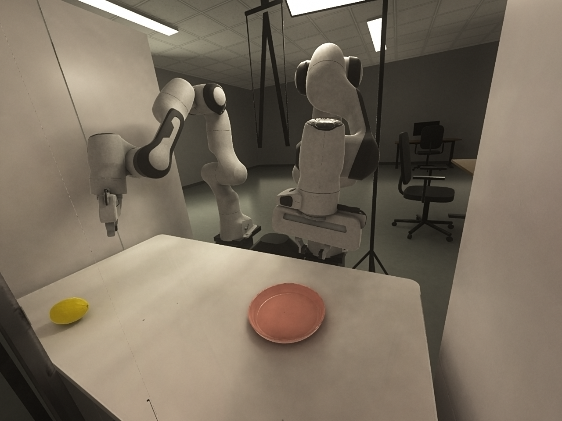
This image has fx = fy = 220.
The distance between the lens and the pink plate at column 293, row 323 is 0.545 m.
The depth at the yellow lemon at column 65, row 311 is 0.587 m.
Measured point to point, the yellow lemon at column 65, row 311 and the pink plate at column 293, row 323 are 0.599 m apart.
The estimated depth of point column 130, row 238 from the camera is 1.048 m.
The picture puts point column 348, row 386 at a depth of 0.407 m.
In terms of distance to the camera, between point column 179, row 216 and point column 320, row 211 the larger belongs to point column 179, row 216.
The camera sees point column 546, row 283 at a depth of 0.206 m.
